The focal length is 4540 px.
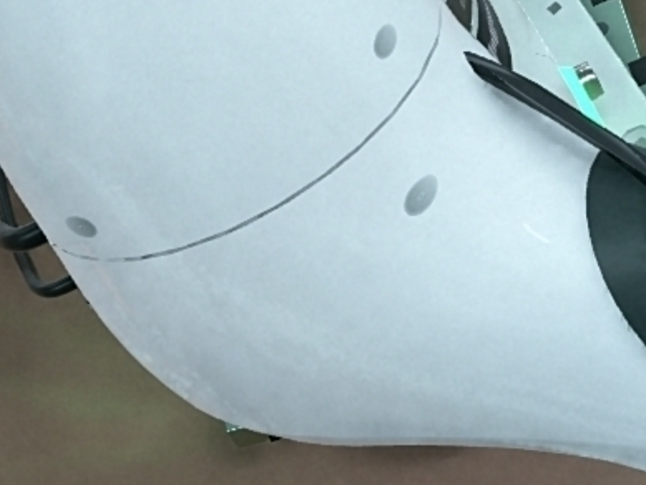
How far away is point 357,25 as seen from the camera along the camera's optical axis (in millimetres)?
1032

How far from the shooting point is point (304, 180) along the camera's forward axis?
1.031 meters

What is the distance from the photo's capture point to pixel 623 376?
3.486 feet

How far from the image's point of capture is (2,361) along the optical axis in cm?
176.1

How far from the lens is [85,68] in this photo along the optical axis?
39.98 inches

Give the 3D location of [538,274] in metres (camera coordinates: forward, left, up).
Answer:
(1.055, -0.050, -0.007)

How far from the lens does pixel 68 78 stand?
1.018 m

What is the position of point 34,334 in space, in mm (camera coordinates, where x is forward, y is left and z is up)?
(1763, 112, -36)

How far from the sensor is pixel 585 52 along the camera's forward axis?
1.694 meters

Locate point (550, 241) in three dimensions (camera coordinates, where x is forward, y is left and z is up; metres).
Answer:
(1.057, -0.053, 0.000)

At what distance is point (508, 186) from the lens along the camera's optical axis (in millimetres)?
1057

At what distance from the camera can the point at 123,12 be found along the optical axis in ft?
3.307
